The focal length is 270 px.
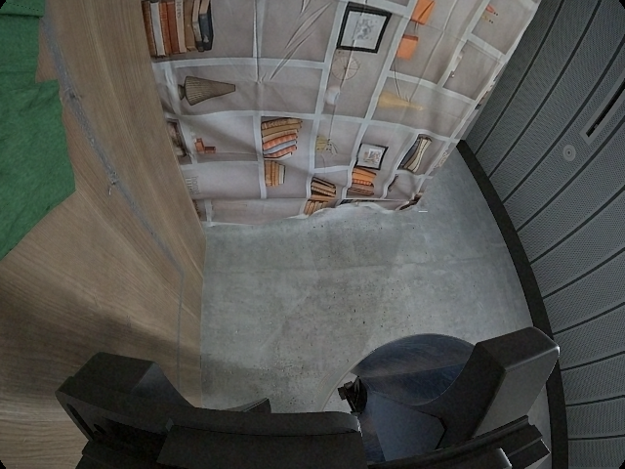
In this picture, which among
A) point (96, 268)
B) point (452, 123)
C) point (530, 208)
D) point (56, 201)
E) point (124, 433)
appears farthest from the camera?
point (530, 208)

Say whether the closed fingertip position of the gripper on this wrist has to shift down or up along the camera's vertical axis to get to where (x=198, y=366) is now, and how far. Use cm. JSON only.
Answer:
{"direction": "down", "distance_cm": 34.0}

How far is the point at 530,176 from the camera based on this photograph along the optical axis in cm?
111.0

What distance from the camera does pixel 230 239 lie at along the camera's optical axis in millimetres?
1043

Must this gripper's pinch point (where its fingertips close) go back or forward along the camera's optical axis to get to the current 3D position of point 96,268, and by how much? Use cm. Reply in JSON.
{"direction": "forward", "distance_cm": 15.9}

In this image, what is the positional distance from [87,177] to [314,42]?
1.617 feet

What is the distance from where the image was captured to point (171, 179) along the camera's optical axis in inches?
24.28

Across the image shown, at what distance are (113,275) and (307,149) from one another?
1.967 ft

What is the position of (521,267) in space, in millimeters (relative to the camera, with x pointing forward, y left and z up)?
(1129, -1143, -179)

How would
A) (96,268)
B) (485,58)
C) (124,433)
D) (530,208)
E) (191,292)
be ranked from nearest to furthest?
(124,433), (96,268), (485,58), (191,292), (530,208)

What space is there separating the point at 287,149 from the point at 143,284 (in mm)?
519

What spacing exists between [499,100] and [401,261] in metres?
1.267

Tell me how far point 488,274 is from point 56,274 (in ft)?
4.830

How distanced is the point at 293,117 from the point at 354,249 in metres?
0.616

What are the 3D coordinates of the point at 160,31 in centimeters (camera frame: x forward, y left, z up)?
(36.3, 30.6, 40.8)

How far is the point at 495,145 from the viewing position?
136.0cm

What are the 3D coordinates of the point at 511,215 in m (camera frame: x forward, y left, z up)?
(1.294, -1.203, 0.115)

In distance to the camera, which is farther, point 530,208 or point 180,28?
point 530,208

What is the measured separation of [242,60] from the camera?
474mm

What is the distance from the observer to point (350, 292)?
0.985 m

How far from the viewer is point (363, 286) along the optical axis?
1003 millimetres

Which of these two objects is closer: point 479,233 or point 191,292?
point 191,292

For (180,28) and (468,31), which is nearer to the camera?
(180,28)

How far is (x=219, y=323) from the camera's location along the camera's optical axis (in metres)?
0.866

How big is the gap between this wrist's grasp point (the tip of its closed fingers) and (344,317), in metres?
0.832

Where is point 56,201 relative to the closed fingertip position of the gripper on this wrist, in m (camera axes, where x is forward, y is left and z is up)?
(0.070, 0.301, 0.136)

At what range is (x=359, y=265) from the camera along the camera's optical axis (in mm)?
1050
